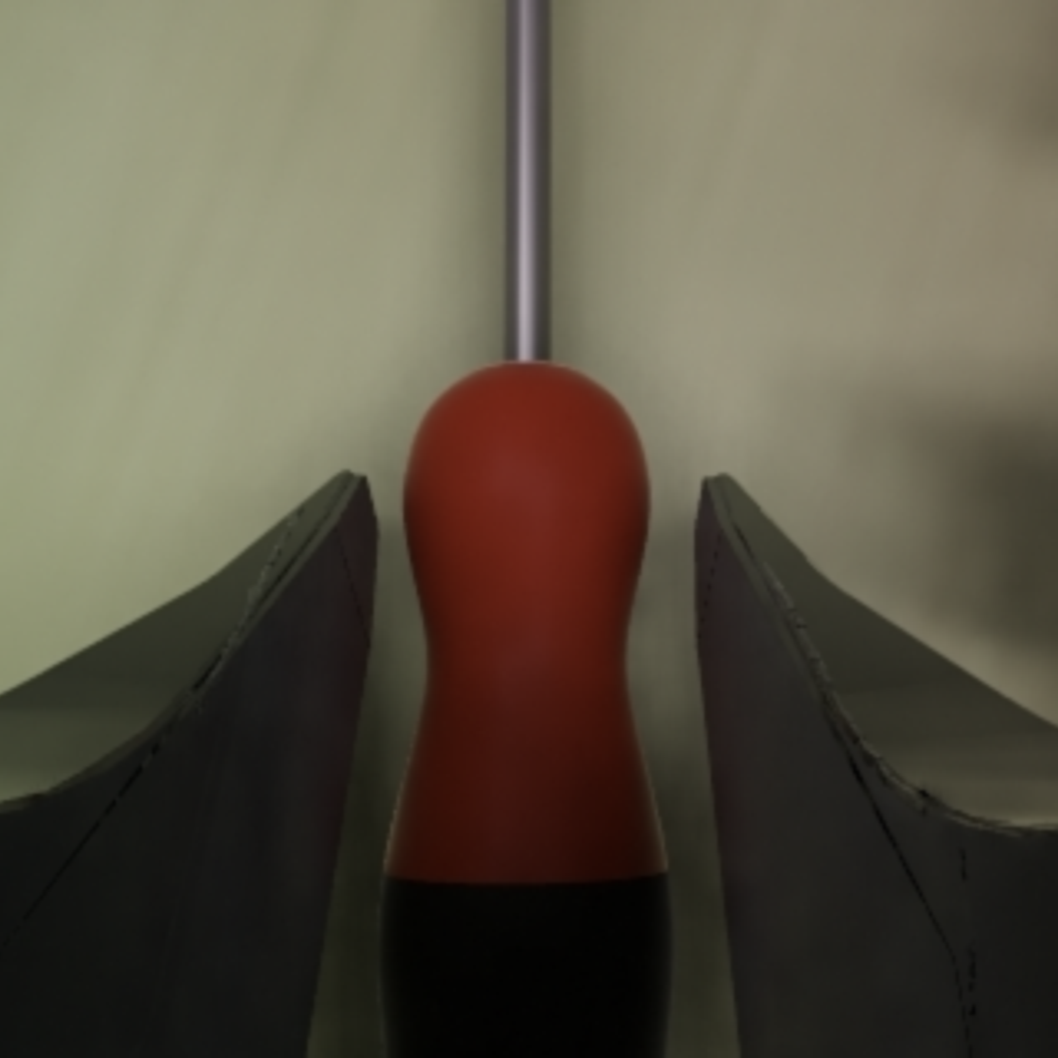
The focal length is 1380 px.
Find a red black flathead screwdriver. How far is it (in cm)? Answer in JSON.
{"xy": [557, 500], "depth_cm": 13.4}
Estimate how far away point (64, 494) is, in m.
0.159
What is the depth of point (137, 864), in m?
0.078
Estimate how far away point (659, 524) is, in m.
0.161
